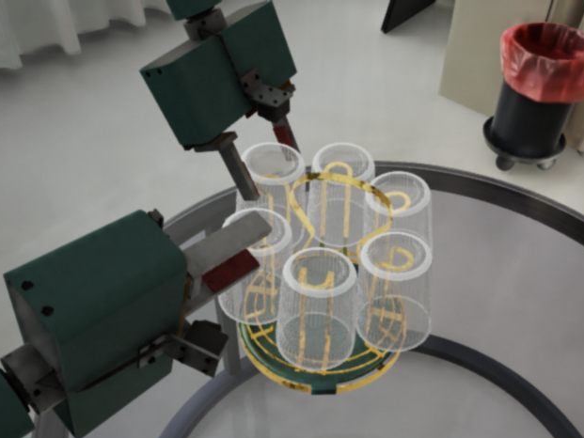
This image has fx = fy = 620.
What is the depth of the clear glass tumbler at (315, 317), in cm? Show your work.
Physical size ≈ 11.7 cm
Edges: (313, 370), (319, 247)
Apparent size = √((319 − 313)² + (370 − 247)²) = 123 px
Depth = focal length × physical size / apparent size = 620 × 11.7 / 123 = 59.0 cm
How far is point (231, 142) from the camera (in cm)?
58.6
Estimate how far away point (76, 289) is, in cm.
28.8
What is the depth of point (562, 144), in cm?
165.3
